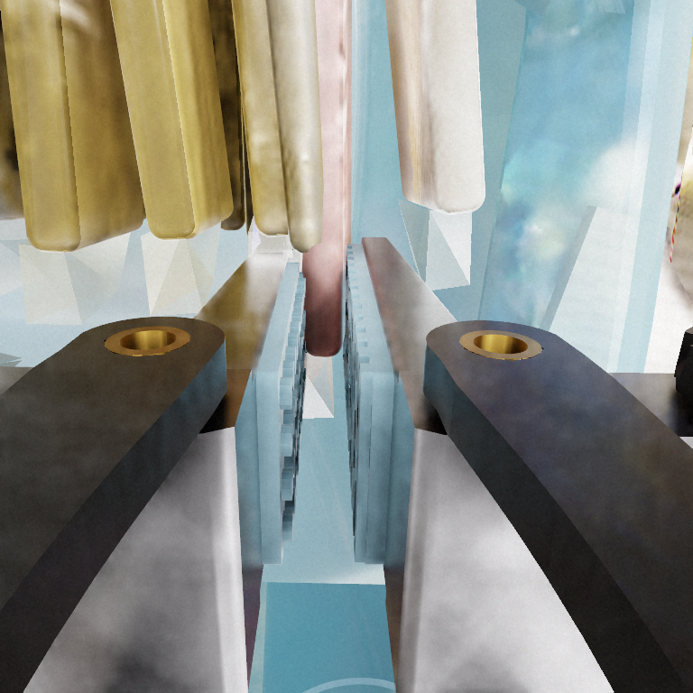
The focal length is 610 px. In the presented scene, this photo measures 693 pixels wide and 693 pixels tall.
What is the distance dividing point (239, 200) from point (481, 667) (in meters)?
0.113

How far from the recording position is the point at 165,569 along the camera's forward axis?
4.5 cm

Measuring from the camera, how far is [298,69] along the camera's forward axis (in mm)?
86

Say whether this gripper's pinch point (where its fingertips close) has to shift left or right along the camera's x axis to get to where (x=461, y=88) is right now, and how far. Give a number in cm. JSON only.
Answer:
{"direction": "right", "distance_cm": 2.0}

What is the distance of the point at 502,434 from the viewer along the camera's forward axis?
33mm

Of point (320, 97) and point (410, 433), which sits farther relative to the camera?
point (320, 97)

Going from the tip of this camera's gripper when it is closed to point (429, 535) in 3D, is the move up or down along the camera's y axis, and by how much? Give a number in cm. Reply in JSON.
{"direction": "down", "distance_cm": 2.2}

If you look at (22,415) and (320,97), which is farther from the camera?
(320,97)

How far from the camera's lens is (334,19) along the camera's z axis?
8.4 centimetres

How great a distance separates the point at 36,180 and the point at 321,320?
0.152ft

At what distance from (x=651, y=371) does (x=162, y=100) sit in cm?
16.2

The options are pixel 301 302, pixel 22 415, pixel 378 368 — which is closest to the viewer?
pixel 22 415

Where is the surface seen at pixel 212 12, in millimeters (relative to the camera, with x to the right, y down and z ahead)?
(-28, -70, 126)

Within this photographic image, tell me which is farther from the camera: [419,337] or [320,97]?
[320,97]

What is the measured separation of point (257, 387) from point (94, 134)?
6.3cm

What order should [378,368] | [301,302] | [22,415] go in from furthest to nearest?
[301,302] → [378,368] → [22,415]

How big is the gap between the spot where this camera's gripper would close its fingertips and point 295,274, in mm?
24

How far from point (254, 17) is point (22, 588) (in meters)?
0.084

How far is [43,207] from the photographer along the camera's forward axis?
89mm

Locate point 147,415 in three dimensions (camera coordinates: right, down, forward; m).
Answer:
(-0.011, 0.004, 0.034)

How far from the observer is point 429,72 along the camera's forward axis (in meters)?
0.087

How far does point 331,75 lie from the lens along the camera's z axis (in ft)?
0.283

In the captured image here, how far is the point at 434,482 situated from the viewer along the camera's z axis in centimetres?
4.3

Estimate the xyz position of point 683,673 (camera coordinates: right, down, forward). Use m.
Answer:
(0.010, 0.010, 0.019)

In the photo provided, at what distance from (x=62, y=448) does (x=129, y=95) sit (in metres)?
0.069

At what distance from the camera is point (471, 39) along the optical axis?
85 mm

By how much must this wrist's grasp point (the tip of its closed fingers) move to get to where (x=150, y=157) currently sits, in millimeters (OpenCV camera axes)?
(-24, -19, -25)
